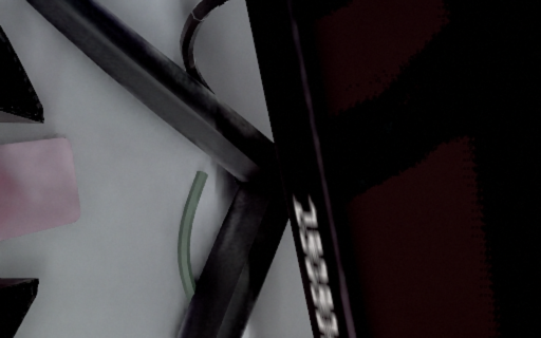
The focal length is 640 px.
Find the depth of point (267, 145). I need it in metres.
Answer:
0.263
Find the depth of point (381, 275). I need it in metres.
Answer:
0.152
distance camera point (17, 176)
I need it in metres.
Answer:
0.213
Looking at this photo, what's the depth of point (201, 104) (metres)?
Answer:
0.240
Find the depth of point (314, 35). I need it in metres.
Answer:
0.146
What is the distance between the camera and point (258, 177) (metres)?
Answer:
0.272
